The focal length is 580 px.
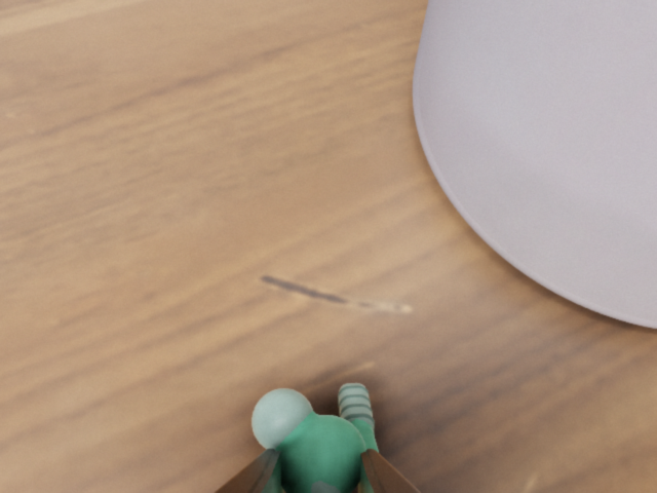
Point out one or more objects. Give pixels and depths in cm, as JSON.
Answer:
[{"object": "earbud", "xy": [327, 455], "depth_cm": 9.8}]

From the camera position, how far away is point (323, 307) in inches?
5.62

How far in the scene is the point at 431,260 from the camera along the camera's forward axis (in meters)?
0.152

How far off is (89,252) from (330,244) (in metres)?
0.060

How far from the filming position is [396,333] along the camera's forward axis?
14.2 cm

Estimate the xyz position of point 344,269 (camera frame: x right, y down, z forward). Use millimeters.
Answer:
(4, 6, 148)

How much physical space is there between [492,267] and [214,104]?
0.298ft

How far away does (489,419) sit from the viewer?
0.439 feet

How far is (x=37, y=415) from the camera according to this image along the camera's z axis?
0.125m

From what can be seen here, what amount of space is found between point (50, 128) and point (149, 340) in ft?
0.225

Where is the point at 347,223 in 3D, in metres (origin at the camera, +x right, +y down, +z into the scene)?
(0.005, -0.006, 0.154)

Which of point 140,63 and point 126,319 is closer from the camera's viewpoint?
point 126,319

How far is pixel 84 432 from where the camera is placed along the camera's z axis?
0.408 ft

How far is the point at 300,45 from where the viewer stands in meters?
0.183

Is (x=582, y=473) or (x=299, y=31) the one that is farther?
(x=299, y=31)

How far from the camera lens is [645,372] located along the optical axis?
143 mm

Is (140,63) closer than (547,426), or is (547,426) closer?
(547,426)

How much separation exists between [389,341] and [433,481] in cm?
3.2
